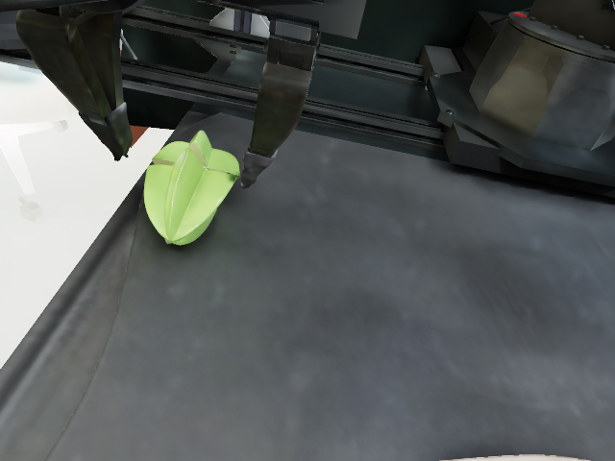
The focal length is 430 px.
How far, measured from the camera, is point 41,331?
0.193 m

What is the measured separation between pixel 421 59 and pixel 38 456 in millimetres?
550

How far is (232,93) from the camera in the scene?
1.247ft

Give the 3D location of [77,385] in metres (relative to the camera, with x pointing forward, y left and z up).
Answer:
(0.177, 0.095, -0.064)

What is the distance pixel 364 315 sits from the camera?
23.3cm

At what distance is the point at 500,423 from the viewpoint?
0.198 meters

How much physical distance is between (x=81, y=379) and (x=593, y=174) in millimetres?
372

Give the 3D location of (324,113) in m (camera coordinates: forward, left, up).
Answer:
(0.385, -0.015, 0.104)

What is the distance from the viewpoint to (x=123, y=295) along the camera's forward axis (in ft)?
0.698

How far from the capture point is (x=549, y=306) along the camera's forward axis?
0.264 metres

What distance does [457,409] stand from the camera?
0.200 meters

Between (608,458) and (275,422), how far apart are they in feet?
0.498

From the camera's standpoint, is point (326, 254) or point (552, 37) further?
point (552, 37)

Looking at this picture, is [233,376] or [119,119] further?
[119,119]

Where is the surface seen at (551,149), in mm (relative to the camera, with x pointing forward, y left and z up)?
(356, -201, 67)

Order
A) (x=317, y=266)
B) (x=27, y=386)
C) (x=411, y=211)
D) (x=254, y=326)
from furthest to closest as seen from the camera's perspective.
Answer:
1. (x=411, y=211)
2. (x=317, y=266)
3. (x=254, y=326)
4. (x=27, y=386)

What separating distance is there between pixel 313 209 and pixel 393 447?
159mm

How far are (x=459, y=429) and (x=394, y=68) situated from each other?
42.9 centimetres

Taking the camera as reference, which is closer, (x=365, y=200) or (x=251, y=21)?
(x=365, y=200)

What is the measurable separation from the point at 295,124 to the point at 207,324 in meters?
0.104

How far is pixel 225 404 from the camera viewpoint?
0.182 meters

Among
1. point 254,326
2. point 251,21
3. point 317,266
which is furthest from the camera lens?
point 251,21

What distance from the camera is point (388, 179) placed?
34.5 cm
